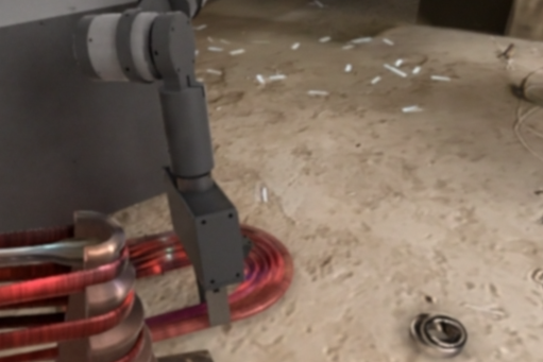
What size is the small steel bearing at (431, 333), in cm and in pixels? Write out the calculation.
Actual size ≈ 6.3 cm
Opposite edges: (410, 328), (466, 342)
Size in pixels = √((466 - 410)² + (342 - 328)²) = 58 px
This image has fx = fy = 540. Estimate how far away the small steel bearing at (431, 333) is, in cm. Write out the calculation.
Depth = focal length · actual size / size in pixels = 540 · 6.3 / 58 = 58.7 cm
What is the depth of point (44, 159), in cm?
66.1
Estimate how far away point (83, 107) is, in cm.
65.9
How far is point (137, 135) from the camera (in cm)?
72.6
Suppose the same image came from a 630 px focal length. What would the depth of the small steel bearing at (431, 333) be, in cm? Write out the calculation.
Depth = focal length · actual size / size in pixels = 630 · 6.3 / 58 = 68.4 cm
